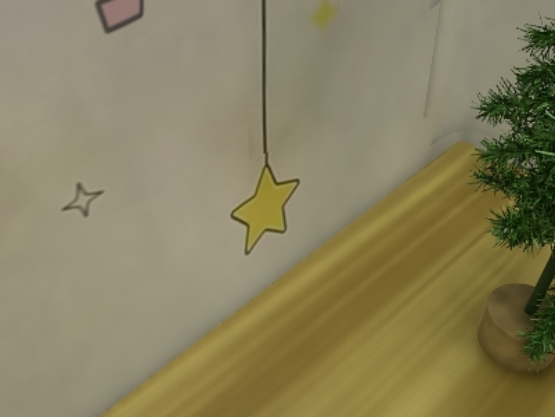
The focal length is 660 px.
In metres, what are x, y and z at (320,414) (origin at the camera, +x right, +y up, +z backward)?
(0.037, -0.177, -0.572)

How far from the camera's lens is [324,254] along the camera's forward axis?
0.722 meters

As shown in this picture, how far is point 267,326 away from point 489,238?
0.283 meters

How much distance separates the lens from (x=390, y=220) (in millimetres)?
768

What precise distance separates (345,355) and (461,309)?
136 mm

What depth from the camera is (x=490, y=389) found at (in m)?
0.595

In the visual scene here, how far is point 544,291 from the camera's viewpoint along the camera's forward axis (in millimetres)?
583

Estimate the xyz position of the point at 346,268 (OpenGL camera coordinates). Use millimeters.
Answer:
(74, -64, -707)

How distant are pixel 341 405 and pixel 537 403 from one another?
0.577ft

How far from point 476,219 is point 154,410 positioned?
0.427 meters

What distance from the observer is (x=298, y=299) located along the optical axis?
0.671 m

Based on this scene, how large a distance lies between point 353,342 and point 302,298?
0.238 ft

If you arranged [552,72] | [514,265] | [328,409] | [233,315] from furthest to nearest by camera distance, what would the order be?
[514,265], [233,315], [328,409], [552,72]

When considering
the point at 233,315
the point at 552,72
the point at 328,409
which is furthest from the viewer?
the point at 233,315

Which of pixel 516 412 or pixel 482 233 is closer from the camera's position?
pixel 516 412

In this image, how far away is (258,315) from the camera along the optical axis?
65.4cm

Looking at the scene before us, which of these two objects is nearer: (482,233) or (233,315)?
(233,315)

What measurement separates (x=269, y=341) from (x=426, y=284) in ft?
0.596

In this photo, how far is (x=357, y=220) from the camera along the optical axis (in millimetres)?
766

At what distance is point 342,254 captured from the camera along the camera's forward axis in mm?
723

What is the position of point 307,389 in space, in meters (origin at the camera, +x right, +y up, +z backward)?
(0.027, -0.161, -0.590)

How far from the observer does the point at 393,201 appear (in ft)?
2.609

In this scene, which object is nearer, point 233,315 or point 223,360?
point 223,360
